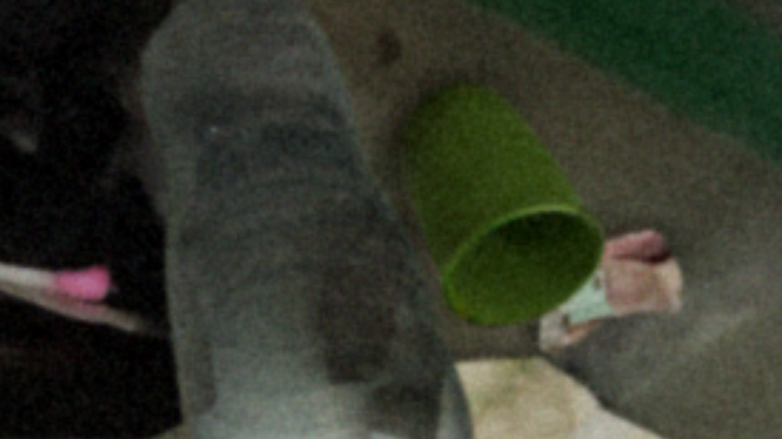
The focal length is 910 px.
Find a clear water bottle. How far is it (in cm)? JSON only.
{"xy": [309, 397], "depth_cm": 22.9}
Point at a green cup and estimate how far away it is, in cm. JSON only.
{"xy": [515, 198], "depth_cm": 36.9}
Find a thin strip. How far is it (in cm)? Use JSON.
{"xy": [75, 309], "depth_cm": 48.1}
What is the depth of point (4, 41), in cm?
36.7
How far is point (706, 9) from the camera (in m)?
0.429
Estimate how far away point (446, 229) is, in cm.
38.6
